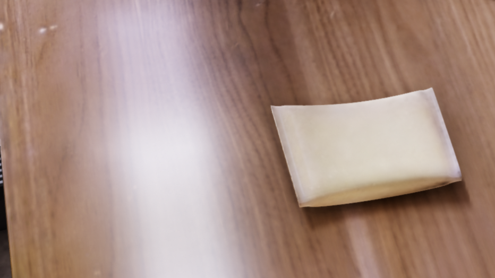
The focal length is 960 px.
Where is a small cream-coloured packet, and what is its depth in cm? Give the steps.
Position in the image: (384, 147)
Edges: (285, 157), (449, 138)
Size in pixels = √((449 − 285)² + (157 − 138)²) = 165 px
Actual size ≈ 10.6 cm
Depth = focal length × actual size ÷ size in pixels = 960 × 10.6 ÷ 165 = 61.7 cm
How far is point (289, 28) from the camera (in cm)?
69.3
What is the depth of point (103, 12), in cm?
70.8
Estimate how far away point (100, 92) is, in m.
0.674
